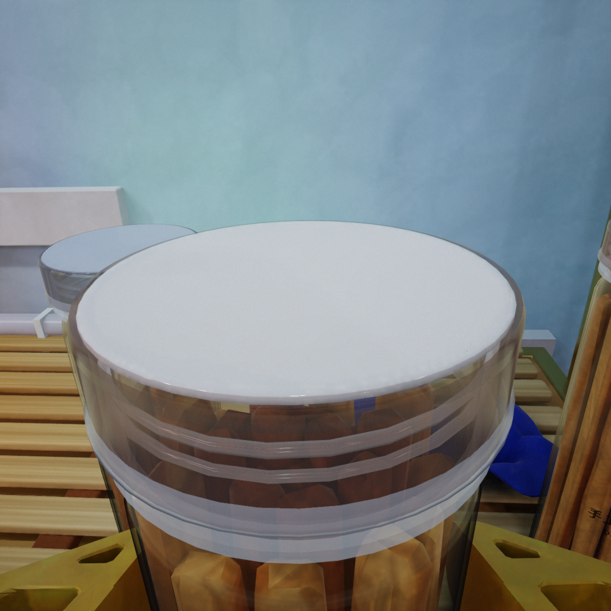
Of pixel (x=74, y=231) and pixel (x=499, y=91), the one in front from the camera's view is pixel (x=499, y=91).
From the viewpoint of this photo, pixel (x=349, y=196) is 19.2 in away.
In camera coordinates, pixel (x=82, y=252) has a depth of 6.4 in.
The range from the camera to pixel (x=531, y=155) is 18.1 in.
Between pixel (x=577, y=193) and pixel (x=60, y=473), the one more in the foreground is pixel (x=60, y=473).
The actual distance between pixel (x=499, y=91) and pixel (x=60, y=473) is close to 19.3 in.
